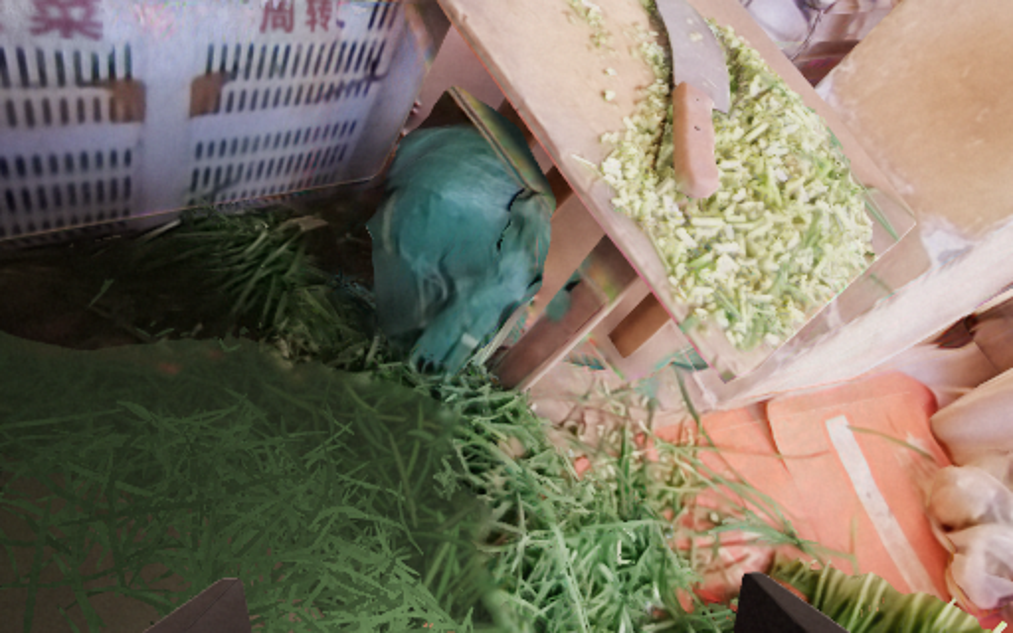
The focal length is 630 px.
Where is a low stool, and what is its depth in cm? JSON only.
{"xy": [547, 335], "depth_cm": 64.5}
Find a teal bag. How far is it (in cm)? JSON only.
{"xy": [475, 175], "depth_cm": 55.7}
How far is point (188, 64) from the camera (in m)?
0.509
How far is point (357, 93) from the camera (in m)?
0.652
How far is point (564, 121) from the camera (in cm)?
44.7
